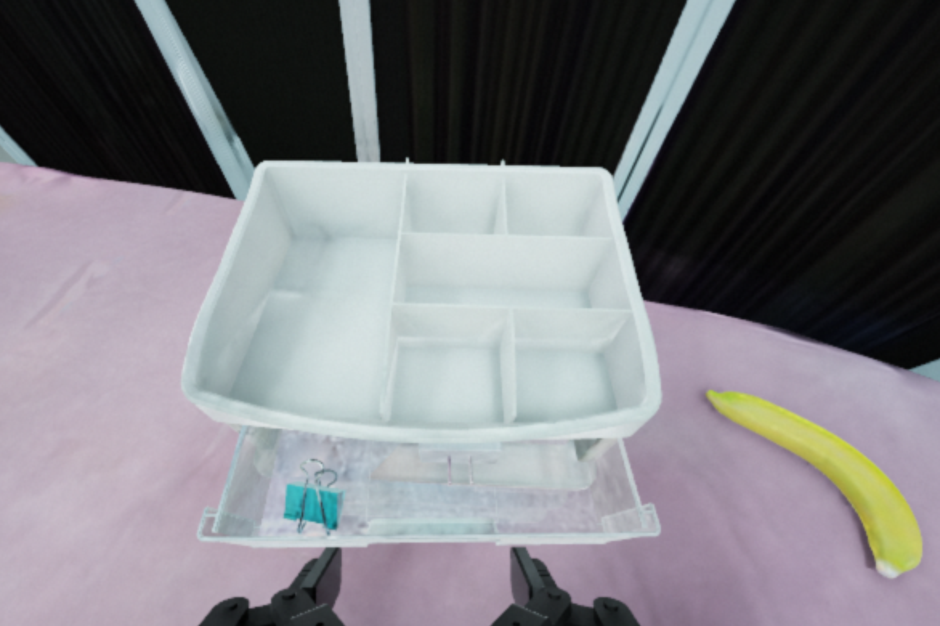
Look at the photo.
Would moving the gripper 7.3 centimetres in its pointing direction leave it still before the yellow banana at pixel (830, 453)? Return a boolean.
True
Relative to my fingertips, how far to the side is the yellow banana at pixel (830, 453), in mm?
367 millimetres to the right.
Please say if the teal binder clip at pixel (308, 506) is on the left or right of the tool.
Left.
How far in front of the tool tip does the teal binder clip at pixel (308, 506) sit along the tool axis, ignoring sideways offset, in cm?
Around 1.9 centimetres.
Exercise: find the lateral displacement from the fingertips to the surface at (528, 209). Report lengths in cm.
6.4 centimetres to the right.
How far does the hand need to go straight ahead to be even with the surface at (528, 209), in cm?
Around 3.4 centimetres.
